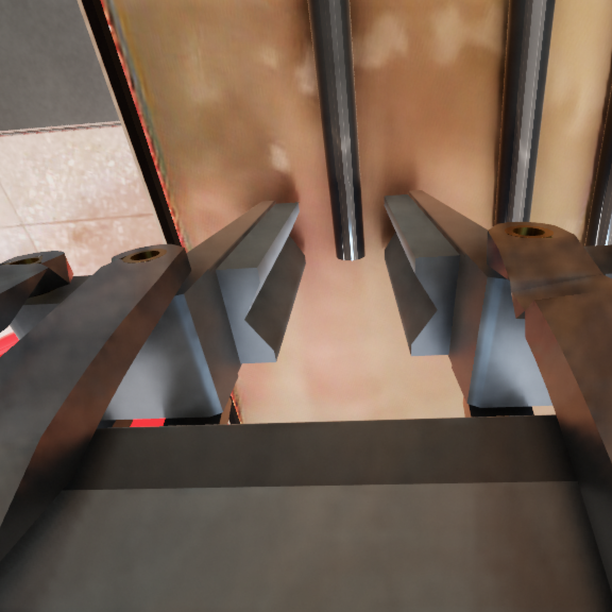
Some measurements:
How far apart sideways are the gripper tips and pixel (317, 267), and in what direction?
1.0cm to the left.
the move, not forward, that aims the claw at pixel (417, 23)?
1.9cm to the right, 5.5cm up.
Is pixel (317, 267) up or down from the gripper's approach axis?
Down.
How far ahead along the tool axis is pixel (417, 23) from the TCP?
Around 0.6cm.
